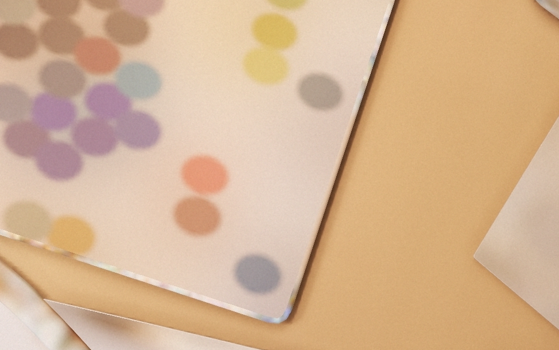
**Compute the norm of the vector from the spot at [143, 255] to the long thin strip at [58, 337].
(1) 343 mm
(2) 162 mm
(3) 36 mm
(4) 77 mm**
3

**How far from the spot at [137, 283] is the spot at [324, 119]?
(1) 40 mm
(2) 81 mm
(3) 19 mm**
2

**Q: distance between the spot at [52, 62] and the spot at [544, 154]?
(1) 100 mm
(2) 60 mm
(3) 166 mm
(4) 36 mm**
3

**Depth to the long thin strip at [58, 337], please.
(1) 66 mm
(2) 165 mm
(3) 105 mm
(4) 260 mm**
2

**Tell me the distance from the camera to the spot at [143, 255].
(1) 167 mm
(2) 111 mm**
1

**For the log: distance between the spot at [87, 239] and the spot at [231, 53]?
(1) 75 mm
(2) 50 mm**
1

